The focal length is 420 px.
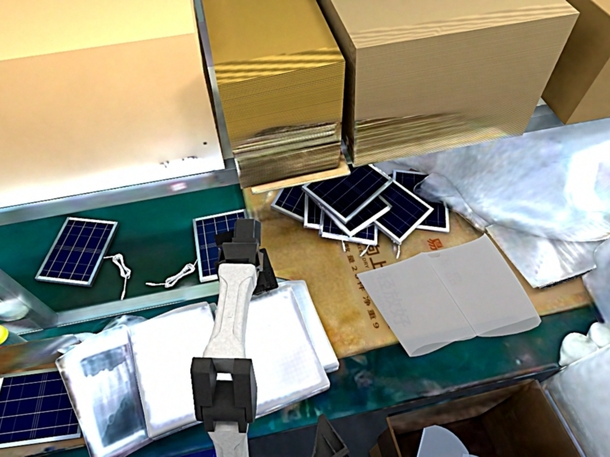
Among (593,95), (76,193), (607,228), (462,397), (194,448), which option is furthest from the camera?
(607,228)

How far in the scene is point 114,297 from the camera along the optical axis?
1155 millimetres

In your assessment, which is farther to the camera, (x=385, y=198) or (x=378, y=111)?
(x=385, y=198)

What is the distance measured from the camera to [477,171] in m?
1.22

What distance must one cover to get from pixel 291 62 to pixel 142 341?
0.69 metres

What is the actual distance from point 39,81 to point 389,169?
3.385 ft

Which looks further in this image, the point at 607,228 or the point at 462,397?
the point at 607,228

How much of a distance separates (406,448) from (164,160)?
3.771 feet

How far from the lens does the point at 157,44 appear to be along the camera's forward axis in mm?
598

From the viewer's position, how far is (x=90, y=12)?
0.63 metres

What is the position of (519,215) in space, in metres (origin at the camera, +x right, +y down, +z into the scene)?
(0.576, -0.035, 1.161)

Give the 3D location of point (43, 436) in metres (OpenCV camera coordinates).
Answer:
(-0.595, 0.472, 0.930)

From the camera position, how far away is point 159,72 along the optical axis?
0.63 meters

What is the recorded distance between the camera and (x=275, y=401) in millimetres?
871

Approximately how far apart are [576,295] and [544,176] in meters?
0.33

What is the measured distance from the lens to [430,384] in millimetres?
1022

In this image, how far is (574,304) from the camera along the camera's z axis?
1.13 metres
